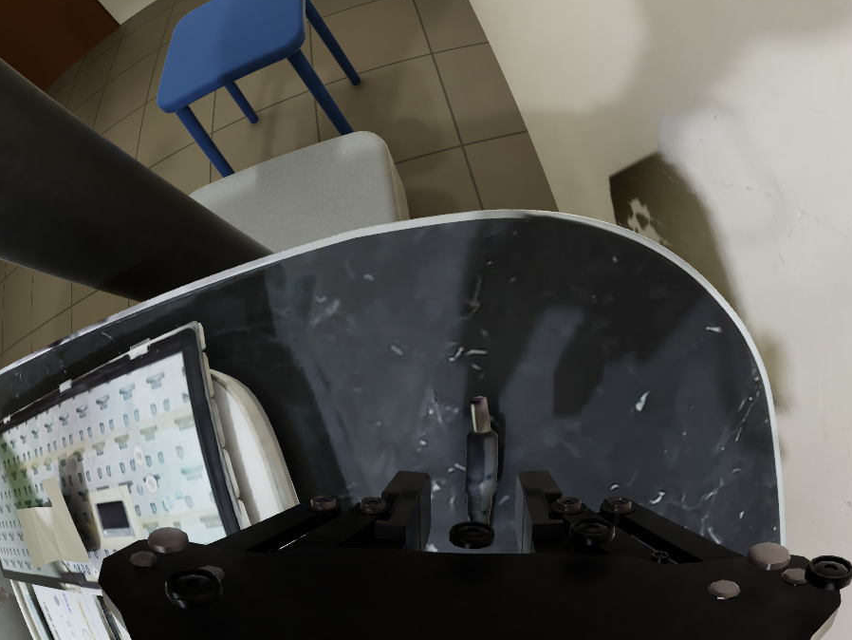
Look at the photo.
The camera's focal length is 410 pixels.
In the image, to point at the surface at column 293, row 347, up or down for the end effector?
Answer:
up
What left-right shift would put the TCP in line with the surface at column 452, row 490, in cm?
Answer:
left: 0.8
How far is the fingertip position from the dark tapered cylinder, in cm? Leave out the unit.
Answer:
2.4
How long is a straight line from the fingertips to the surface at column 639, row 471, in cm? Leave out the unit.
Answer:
6.7
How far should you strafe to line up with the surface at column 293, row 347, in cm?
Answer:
left: 6.7
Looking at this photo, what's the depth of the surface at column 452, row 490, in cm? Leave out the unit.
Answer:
13.2
